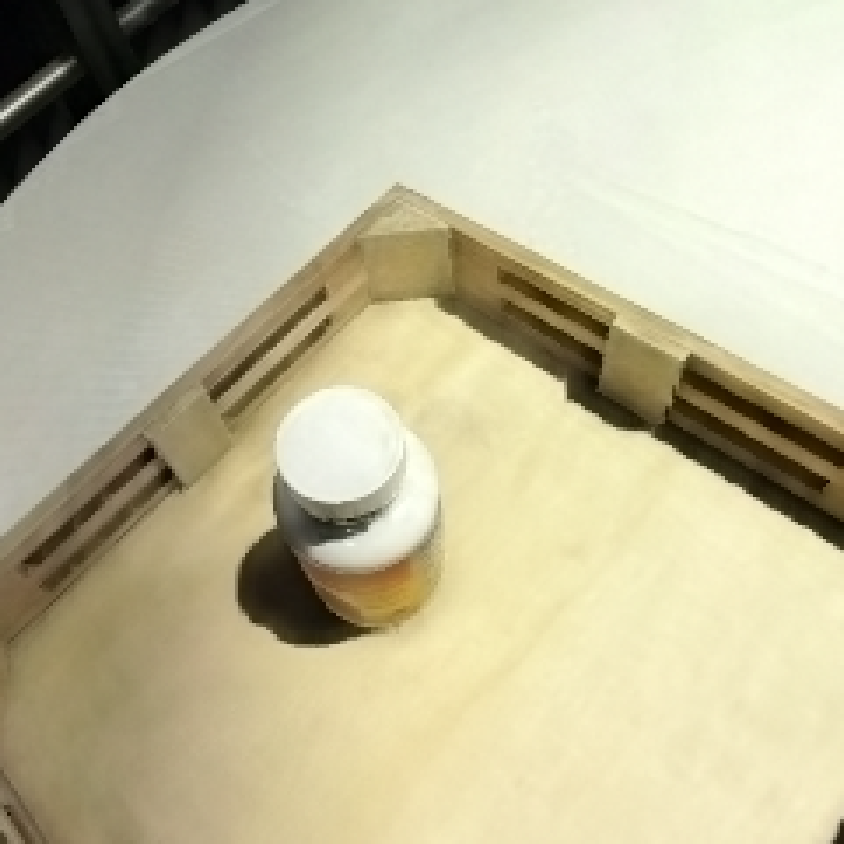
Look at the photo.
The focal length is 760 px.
Operator: I'm wondering whether the white bottle lid is less wide than 0.7 inches.
Robot: no
Operator: Distance of the white bottle at <369, 583> from the lens? In inches, please.
Robot: About 9.9 inches from the camera.
